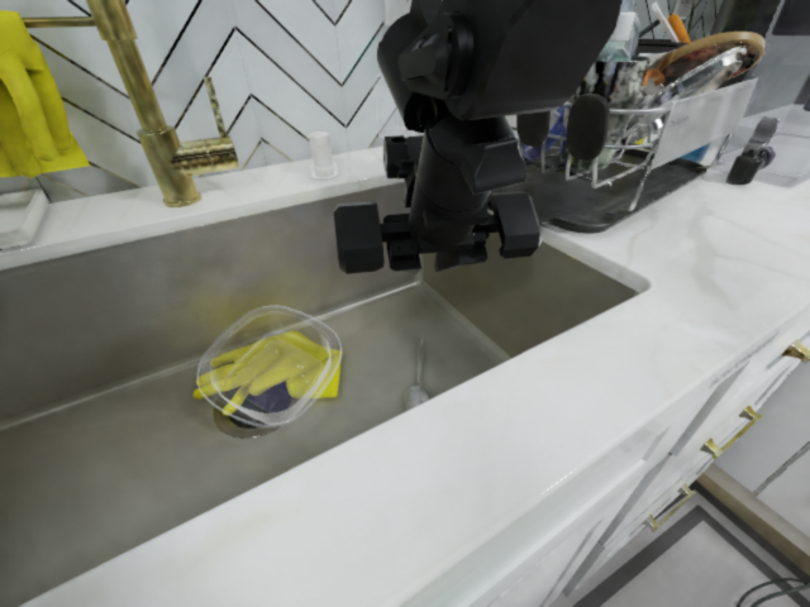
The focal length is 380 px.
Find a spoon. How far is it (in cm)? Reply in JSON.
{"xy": [420, 393], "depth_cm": 53.3}
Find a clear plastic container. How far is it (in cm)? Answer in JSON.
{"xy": [261, 381], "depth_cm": 55.2}
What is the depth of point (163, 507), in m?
0.43
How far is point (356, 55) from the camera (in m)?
0.62
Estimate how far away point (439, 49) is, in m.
0.17
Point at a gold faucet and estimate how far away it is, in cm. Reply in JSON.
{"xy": [161, 157], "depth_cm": 47.1}
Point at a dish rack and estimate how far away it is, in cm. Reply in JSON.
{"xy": [719, 110], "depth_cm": 44.6}
